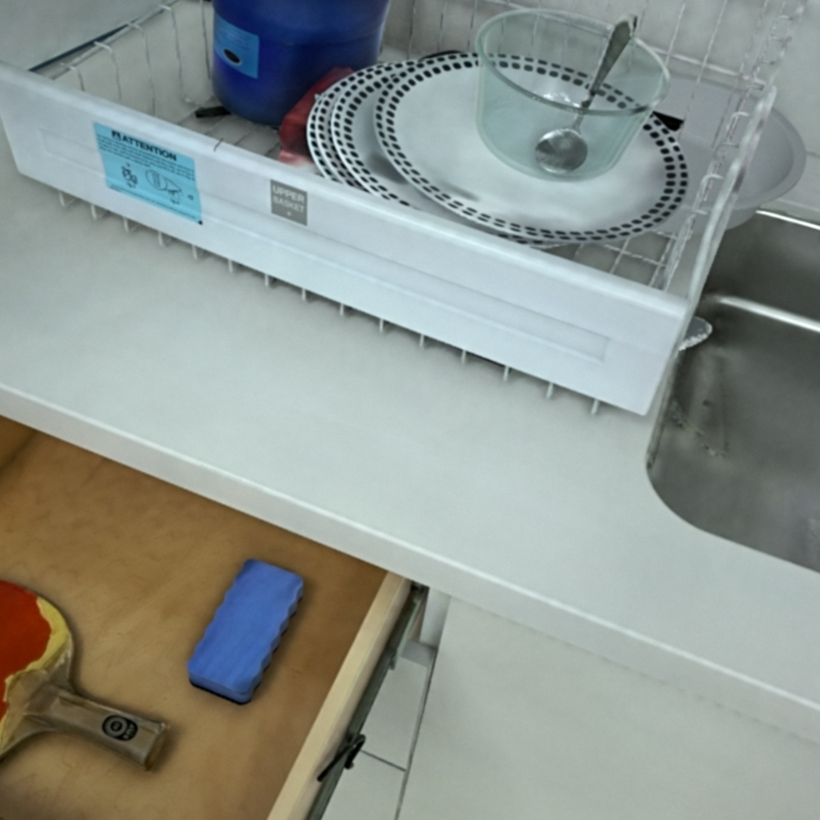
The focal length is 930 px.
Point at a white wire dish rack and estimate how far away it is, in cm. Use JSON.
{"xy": [259, 193], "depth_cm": 67.6}
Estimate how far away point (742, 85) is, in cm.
94.5
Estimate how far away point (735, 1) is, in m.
0.896
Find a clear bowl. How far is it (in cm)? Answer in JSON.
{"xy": [531, 97], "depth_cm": 68.4}
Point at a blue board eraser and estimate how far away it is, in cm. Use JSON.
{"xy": [255, 600], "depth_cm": 73.3}
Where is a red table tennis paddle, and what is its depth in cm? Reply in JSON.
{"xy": [14, 655], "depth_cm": 70.0}
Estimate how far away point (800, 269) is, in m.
0.935
